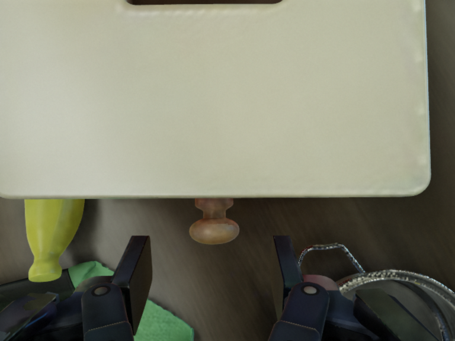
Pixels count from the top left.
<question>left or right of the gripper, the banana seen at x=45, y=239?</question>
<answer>Left</answer>
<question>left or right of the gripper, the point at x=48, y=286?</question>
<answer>Left</answer>
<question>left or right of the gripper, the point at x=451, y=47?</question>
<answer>Right</answer>
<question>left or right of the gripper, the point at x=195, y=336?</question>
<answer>Left</answer>
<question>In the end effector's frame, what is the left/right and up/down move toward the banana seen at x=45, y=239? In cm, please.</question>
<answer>8.9 cm to the left and 1.2 cm down</answer>
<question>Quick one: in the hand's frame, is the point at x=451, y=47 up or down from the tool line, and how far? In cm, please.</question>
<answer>8.3 cm up</answer>
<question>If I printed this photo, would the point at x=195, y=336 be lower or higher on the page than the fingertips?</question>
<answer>Lower</answer>
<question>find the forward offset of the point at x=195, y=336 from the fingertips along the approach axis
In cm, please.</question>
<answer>4.1 cm</answer>
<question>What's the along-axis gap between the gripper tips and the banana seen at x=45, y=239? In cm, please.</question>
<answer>3.6 cm</answer>
